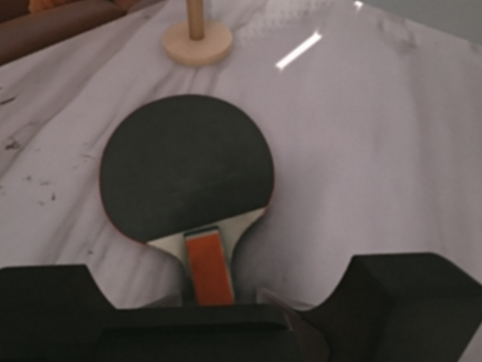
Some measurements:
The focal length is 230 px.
Prompt: Sideways, where's the black ping pong bat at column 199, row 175 compared to the fingertips?
Response: left 14 millimetres

Prompt: Sideways, where's the wooden mug tree stand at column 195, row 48 compared to the fingertips?
[A] left 24 millimetres [B] right 24 millimetres
Response: A

Prompt: Sideways, where's the surface at column 134, row 181 compared to the fingertips?
[A] right 68 millimetres [B] left 68 millimetres
Response: B

Prompt: Sideways, where's the surface at column 454, row 69 compared to the fingertips?
[A] left 292 millimetres [B] right 292 millimetres
Response: B

